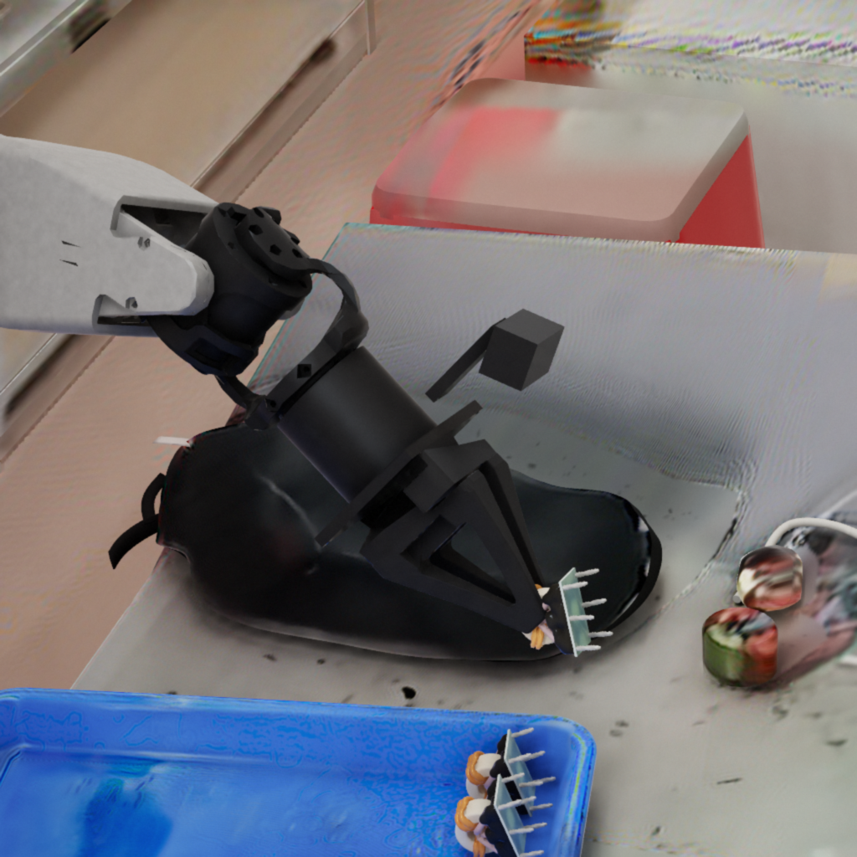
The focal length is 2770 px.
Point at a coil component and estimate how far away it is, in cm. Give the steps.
Position in the image: (565, 621)
Edges: (556, 584), (574, 655)
Span in pixels = sqrt((574 - 556)**2 + (655 - 584)**2) = 73 px
True span ~ 3.5 cm
Depth = focal length * true span / span in pixels = 2770 * 3.5 / 73 = 132.8 cm
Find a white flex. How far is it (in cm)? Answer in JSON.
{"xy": [797, 522], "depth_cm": 159.9}
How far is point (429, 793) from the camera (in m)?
1.398
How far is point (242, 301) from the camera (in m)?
1.309
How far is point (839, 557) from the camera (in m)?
1.582
